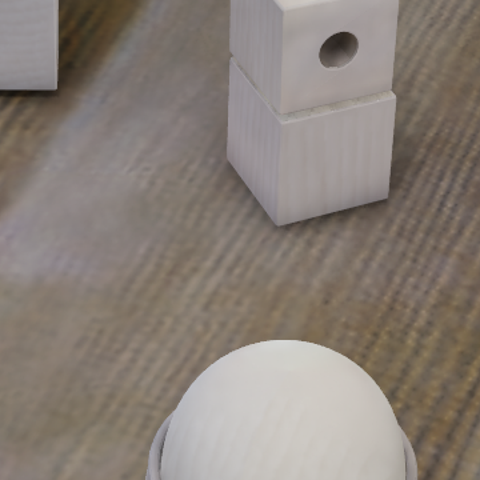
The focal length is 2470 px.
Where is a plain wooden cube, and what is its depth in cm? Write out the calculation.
Location: (312, 162)
Opposite edges: (228, 139), (391, 152)
Size in the image = √((391 - 228)² + (152 - 139)²) = 164 px
Physical size ≈ 4.1 cm
Depth = focal length · physical size / size in the image = 2470 · 4.1 / 164 = 61.8 cm
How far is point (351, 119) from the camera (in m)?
0.569
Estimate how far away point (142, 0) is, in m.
0.656
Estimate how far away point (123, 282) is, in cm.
56.3
